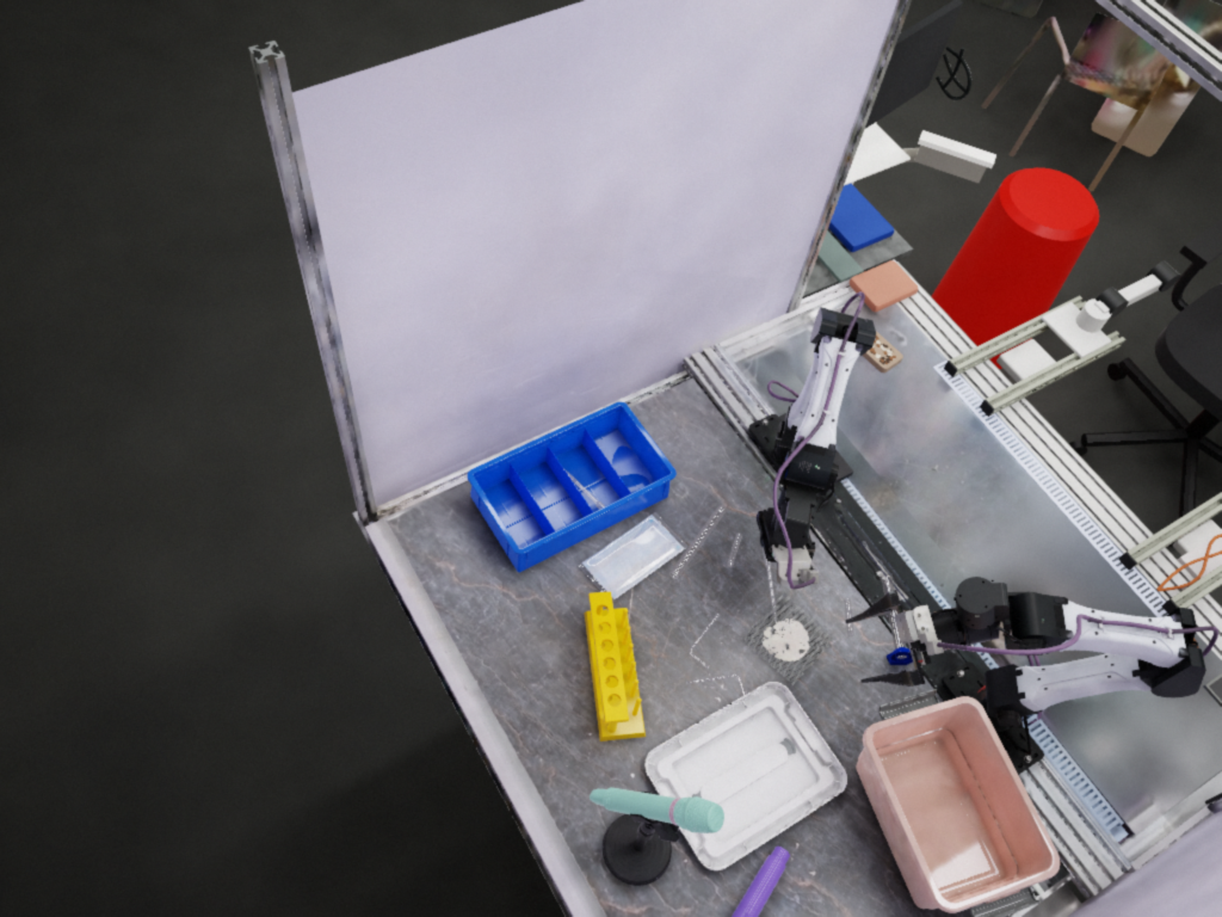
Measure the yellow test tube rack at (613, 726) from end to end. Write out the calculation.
Real span ≈ 24.7 cm
Opposite edges: (604, 592), (623, 738)
Apparent span = √((623 − 604)² + (738 − 592)²) = 147 px
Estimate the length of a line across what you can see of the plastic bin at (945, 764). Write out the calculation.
Real span ≈ 23.3 cm
Opposite edges: (885, 837), (1020, 777)
Apparent span = √((1020 − 885)² + (837 − 777)²) = 148 px
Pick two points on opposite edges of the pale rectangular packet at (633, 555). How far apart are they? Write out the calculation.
Real span ≈ 9.3 cm
Opposite edges: (620, 537), (647, 576)
Apparent span = √((647 − 620)² + (576 − 537)²) = 47 px
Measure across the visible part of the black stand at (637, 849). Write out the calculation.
Real span ≈ 11.2 cm
Opposite edges: (602, 838), (670, 860)
Apparent span = √((670 − 602)² + (860 − 838)²) = 71 px
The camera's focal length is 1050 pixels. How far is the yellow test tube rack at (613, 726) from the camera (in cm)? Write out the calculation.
Distance = focal length × real span ÷ apparent span = 1050 × 24.7 ÷ 147 = 176.4 cm
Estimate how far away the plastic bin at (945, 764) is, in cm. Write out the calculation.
Distance = focal length × real span ÷ apparent span = 1050 × 23.3 ÷ 148 = 165.3 cm
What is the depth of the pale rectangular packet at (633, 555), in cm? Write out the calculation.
Distance = focal length × real span ÷ apparent span = 1050 × 9.3 ÷ 47 = 207.8 cm
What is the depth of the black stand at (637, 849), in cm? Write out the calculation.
Distance = focal length × real span ÷ apparent span = 1050 × 11.2 ÷ 71 = 165.6 cm
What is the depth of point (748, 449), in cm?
213.8
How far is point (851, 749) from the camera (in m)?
1.802
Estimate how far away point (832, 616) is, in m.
1.932
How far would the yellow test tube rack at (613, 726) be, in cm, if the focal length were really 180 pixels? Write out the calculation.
Distance = focal length × real span ÷ apparent span = 180 × 24.7 ÷ 147 = 30.2 cm
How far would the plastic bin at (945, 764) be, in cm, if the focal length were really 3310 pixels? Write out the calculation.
Distance = focal length × real span ÷ apparent span = 3310 × 23.3 ÷ 148 = 521.1 cm
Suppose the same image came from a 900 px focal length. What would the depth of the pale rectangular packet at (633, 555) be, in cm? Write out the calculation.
Distance = focal length × real span ÷ apparent span = 900 × 9.3 ÷ 47 = 178.1 cm
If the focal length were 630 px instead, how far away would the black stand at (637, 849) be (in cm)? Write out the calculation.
Distance = focal length × real span ÷ apparent span = 630 × 11.2 ÷ 71 = 99.4 cm
